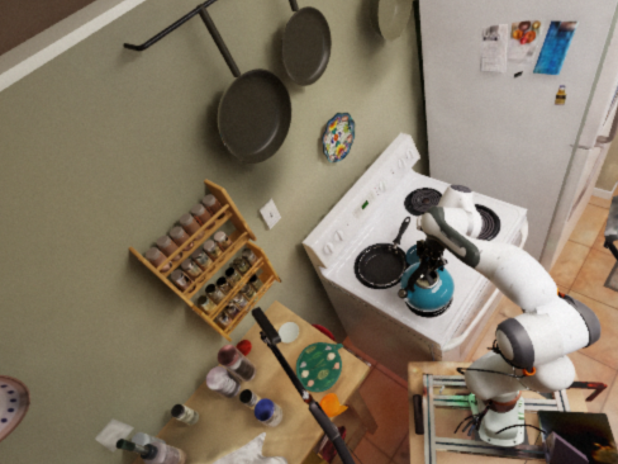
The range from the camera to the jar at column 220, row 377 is 146 centimetres.
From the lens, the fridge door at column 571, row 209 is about 182 centimetres away.
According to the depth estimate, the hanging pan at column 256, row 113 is 121 centimetres from the camera.
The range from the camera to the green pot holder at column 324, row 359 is 151 centimetres.
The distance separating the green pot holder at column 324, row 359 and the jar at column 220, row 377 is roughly 40 centimetres.
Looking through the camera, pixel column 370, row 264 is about 172 centimetres away.
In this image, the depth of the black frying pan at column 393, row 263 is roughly 169 centimetres.
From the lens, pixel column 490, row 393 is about 107 centimetres away.
